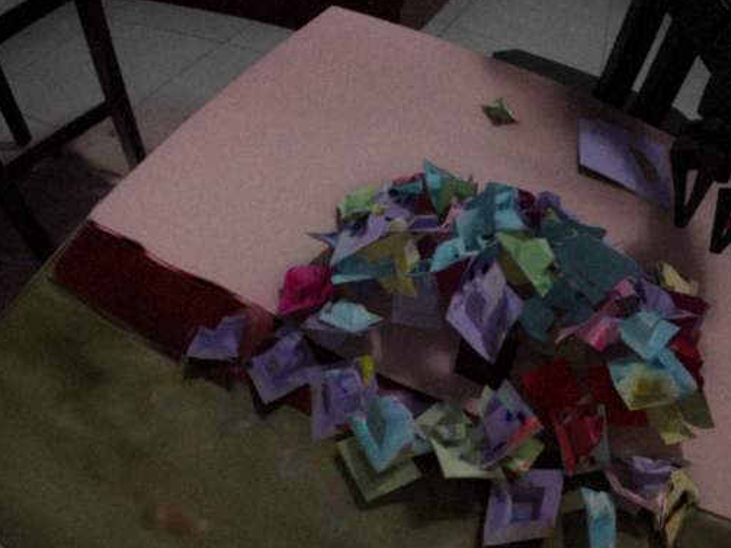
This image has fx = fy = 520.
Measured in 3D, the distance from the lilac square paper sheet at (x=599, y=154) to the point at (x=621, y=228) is 12.0 cm.
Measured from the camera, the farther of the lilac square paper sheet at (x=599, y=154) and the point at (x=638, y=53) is the point at (x=638, y=53).
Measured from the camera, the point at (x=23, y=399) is 34.2 cm away.
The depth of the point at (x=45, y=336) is 37.8 cm.
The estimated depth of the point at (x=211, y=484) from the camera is 32.8 cm.
